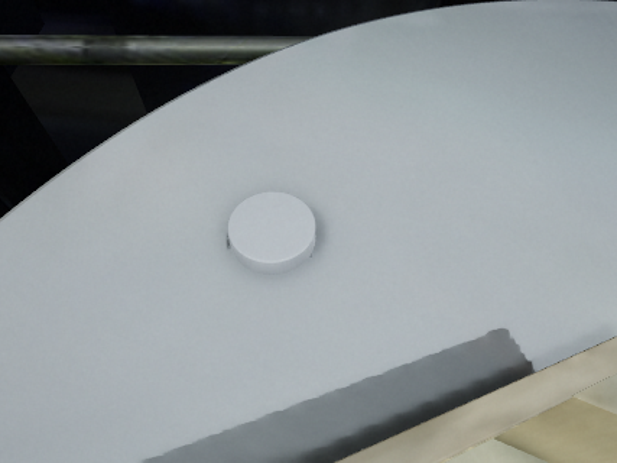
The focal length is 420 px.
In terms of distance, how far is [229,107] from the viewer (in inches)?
10.07

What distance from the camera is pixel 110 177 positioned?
0.726ft

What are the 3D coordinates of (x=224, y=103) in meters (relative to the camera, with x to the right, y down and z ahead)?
(-0.051, -0.078, 0.258)

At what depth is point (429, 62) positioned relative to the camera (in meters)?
0.290

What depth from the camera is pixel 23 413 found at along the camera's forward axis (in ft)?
0.511

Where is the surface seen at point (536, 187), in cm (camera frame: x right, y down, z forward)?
(12.6, -2.4, 22.6)

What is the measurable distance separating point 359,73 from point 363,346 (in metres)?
0.188

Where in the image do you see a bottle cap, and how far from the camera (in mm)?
[268,233], 190 mm

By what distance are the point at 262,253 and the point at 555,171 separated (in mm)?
174

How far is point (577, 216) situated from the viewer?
21.5 centimetres

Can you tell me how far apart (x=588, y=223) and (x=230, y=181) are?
18.8 centimetres

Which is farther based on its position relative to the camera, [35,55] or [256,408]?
[35,55]

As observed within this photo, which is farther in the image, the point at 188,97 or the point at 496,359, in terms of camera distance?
the point at 188,97

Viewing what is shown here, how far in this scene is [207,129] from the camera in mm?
244

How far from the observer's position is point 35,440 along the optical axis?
151 millimetres

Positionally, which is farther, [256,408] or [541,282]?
[541,282]

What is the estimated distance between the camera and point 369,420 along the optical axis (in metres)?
0.156

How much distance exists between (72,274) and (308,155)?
0.128 meters
